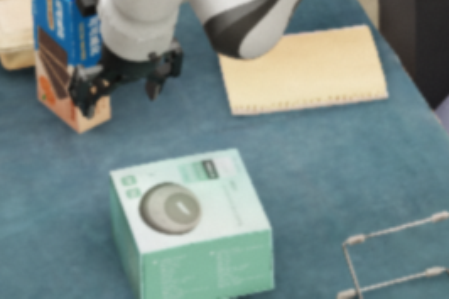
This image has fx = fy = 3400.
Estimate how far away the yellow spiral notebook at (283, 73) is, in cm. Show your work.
Actual size ≈ 20.7 cm
Edges: (224, 81), (379, 61)
Size in pixels = √((379 − 224)² + (81 − 61)²) = 156 px
Distance from the camera = focal length × actual size / size in pixels = 3400 × 20.7 / 156 = 451.2 cm
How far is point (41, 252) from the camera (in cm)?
420.1
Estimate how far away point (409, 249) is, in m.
4.185
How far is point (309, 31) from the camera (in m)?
4.565
